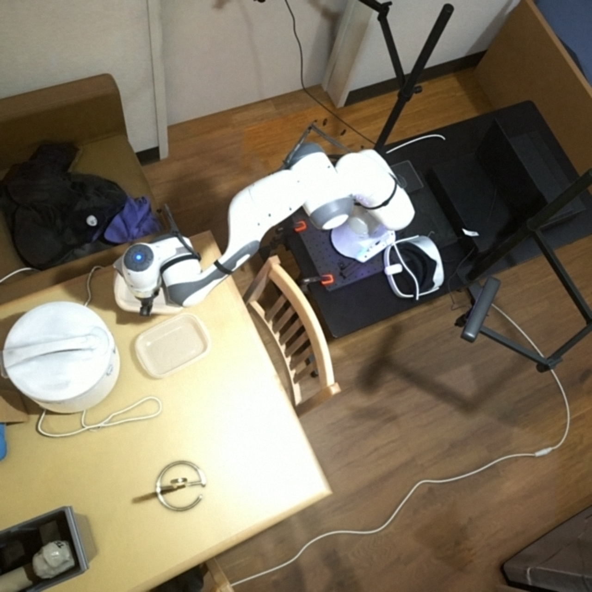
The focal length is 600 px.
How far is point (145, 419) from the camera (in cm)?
173.0
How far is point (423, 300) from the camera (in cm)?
204.7
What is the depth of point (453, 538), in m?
2.53
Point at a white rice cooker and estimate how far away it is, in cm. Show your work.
Location: (68, 336)
Edge pixels: (14, 323), (112, 388)
Span in the image = sqrt((112 - 14)^2 + (388 - 323)^2) = 118 px
Actual span: about 30.9 cm
Depth = focal length * actual span / span in the image = 600 * 30.9 / 118 = 157.1 cm
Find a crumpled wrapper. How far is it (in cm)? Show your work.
Location: (46, 559)
Edge pixels: (46, 544), (60, 573)
Span in the image = sqrt((60 - 46)^2 + (573 - 544)^2) = 32 px
Actual span: about 6.8 cm
Depth = focal length * actual span / span in the image = 600 * 6.8 / 32 = 127.5 cm
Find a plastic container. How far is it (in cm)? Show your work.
Location: (168, 353)
Edge pixels: (139, 361), (206, 328)
Span in the image = sqrt((206 - 139)^2 + (361 - 328)^2) = 75 px
Actual span: about 21.3 cm
Depth = focal length * actual span / span in the image = 600 * 21.3 / 75 = 170.4 cm
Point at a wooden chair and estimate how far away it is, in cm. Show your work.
Location: (274, 270)
Edge pixels: (261, 269), (323, 402)
Span in the image = sqrt((323 - 261)^2 + (402 - 269)^2) = 147 px
Actual span: about 46.5 cm
Depth = focal length * actual span / span in the image = 600 * 46.5 / 147 = 189.8 cm
